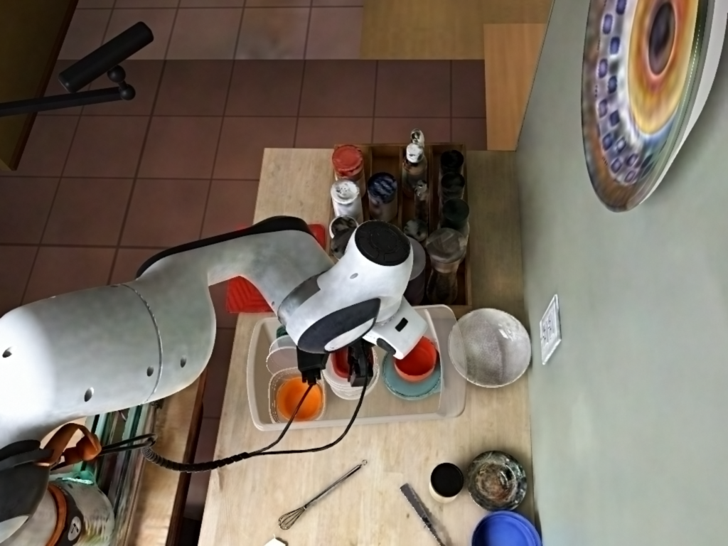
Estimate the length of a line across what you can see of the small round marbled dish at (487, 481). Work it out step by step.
Physical size ≈ 9.6 cm
Endpoints: (466, 481), (526, 481)
Size in pixels = 526 − 466 = 60 px
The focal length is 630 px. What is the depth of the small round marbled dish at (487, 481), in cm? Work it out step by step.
Depth = focal length × physical size / size in pixels = 630 × 9.6 / 60 = 100.8 cm
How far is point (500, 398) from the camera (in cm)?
108.9
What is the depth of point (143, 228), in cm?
234.3
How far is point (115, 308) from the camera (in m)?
0.515
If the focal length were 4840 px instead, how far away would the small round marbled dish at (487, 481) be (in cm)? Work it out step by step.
Depth = focal length × physical size / size in pixels = 4840 × 9.6 / 60 = 774.4 cm
